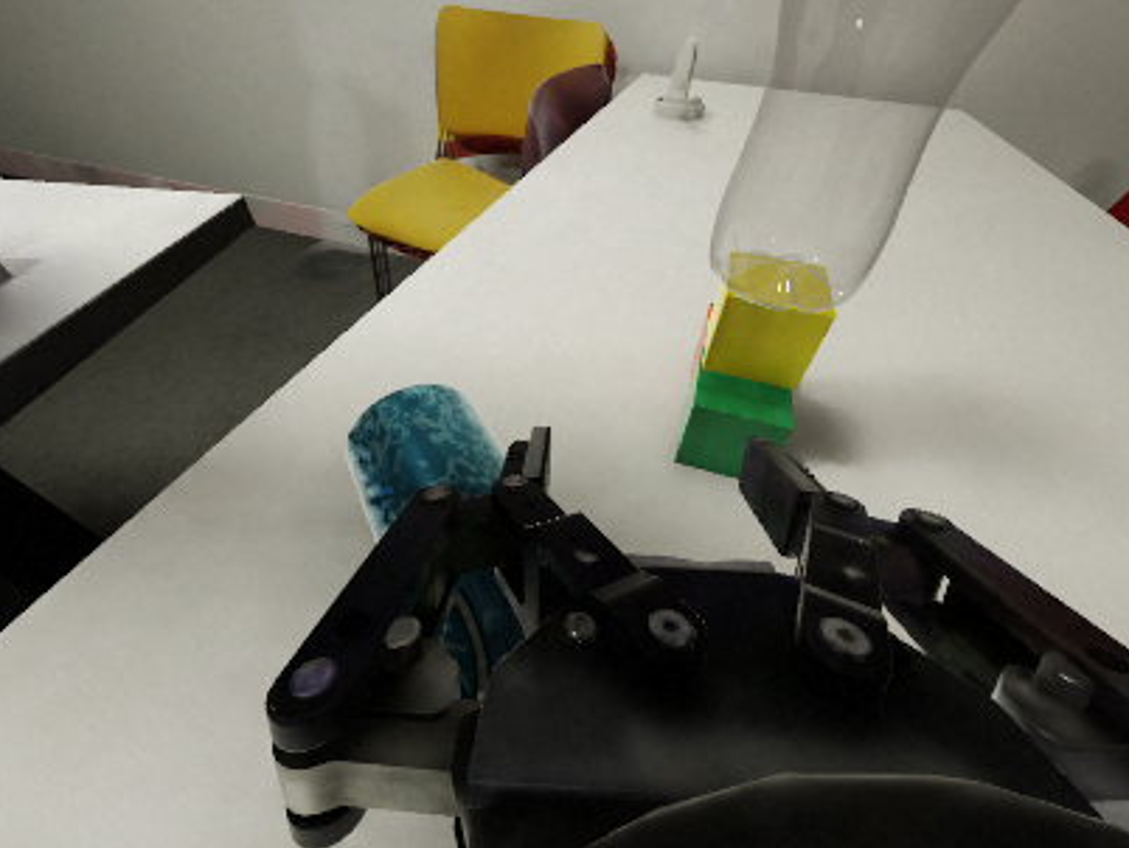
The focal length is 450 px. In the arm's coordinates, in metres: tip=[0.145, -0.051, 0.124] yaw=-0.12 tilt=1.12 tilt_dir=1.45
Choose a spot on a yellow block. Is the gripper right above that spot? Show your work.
Yellow block: pixel (776, 360)
Spot straight below the gripper: (618, 548)
Offset right in the image ≈ 0.076 m
Offset up in the image ≈ 0.073 m
Image right, in the arm's axes = (cos(yaw), sin(yaw)) = (cos(-0.12), sin(-0.12)) = (0.993, -0.120)
Image up, in the arm's axes = (-sin(yaw), cos(yaw)) = (0.120, 0.993)
Move = offset right * image right + offset up * image up = 0.076 * (0.993, -0.120) + 0.073 * (0.120, 0.993) = (0.084, 0.063) m
New position = tip + move = (0.145, -0.051) + (0.084, 0.063) = (0.229, 0.012) m
Distance to move = sqrt(0.084^2 + 0.063^2) = 0.105 m
Lined up (within 0.02 m)? 0.105 >= 0.02, so no
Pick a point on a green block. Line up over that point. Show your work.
Green block: pixel (714, 405)
Spot straight below the gripper: (618, 548)
Offset right in the image ≈ 0.046 m
Offset up in the image ≈ 0.055 m
Image right, in the arm's axes = (cos(yaw), sin(yaw)) = (cos(-0.12), sin(-0.12)) = (0.993, -0.120)
Image up, in the arm's axes = (-sin(yaw), cos(yaw)) = (0.120, 0.993)
Move = offset right * image right + offset up * image up = 0.046 * (0.993, -0.120) + 0.055 * (0.120, 0.993) = (0.052, 0.049) m
New position = tip + move = (0.145, -0.051) + (0.052, 0.049) = (0.197, -0.002) m
Distance to move = sqrt(0.052^2 + 0.049^2) = 0.071 m
Lined up already (within 0.02 m)? 0.071 >= 0.02, so no
